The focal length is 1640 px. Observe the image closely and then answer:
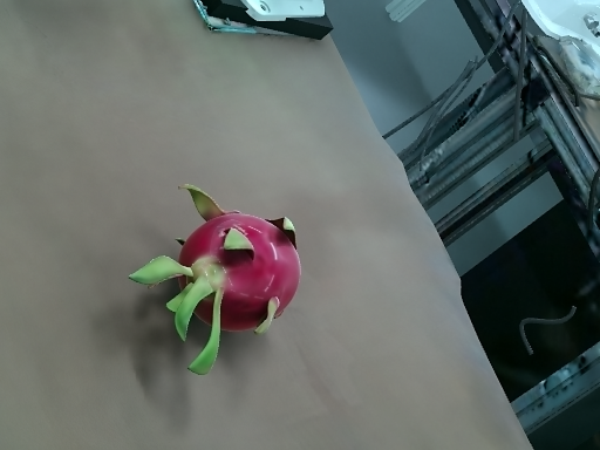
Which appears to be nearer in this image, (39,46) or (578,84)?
(39,46)

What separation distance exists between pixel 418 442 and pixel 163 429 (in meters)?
0.350

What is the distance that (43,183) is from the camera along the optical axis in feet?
4.633

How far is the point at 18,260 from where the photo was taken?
52.34 inches

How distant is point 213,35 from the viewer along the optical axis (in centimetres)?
177.4

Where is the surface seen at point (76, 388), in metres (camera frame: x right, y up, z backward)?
(-0.175, -0.128, -1.292)

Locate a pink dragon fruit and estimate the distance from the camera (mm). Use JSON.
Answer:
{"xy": [239, 292], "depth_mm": 1389}

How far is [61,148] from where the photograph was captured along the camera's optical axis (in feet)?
4.788

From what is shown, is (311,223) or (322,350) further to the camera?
(311,223)

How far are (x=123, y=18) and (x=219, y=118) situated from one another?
0.141m

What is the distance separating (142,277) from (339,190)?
50.4cm

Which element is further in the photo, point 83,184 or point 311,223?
point 311,223

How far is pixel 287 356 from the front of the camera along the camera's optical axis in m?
1.525

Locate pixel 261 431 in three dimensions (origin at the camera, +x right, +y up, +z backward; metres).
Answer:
(-0.033, -0.180, -1.431)

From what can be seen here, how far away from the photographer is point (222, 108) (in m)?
1.698

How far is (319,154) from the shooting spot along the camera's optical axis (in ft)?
5.874

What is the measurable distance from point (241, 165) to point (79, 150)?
0.232 m

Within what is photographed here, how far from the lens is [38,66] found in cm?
150.6
